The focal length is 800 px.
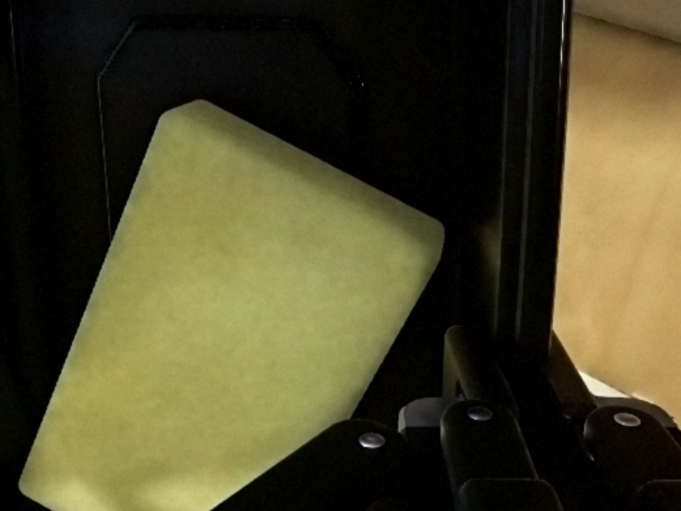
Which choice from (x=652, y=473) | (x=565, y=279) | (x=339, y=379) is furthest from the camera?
(x=565, y=279)

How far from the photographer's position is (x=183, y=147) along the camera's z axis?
17.0 centimetres

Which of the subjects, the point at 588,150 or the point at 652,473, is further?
the point at 588,150

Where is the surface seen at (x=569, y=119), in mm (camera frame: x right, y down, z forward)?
(74, -44, 264)

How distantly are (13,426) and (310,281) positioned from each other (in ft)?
0.336

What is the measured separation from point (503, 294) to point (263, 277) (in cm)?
5.3

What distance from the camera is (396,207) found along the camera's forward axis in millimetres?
181

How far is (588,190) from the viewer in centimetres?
27.2

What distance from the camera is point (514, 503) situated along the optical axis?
9.9 centimetres

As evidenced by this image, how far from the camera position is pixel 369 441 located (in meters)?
0.121

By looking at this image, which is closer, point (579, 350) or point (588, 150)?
point (588, 150)

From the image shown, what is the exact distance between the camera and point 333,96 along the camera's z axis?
18.3cm

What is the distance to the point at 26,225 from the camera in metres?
0.211

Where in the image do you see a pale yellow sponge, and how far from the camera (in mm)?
[251, 366], 184 mm

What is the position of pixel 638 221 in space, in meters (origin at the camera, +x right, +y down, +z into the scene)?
(0.099, -0.011, 0.273)

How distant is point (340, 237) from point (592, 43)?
132mm

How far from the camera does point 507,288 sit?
0.502 feet
